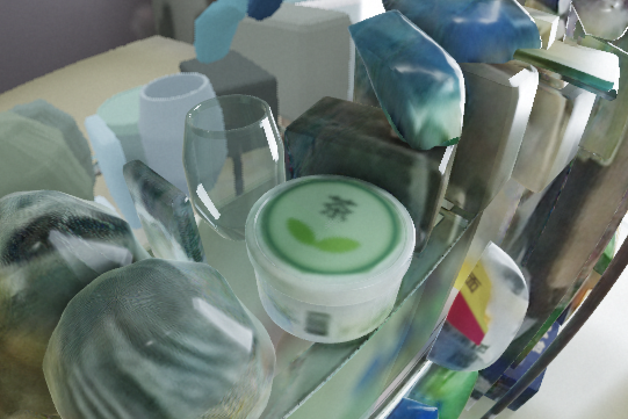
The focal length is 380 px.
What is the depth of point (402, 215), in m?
0.22
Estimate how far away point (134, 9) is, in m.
0.20
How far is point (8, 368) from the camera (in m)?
0.12
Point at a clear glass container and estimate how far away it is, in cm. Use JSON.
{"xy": [221, 192], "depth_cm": 23.8}
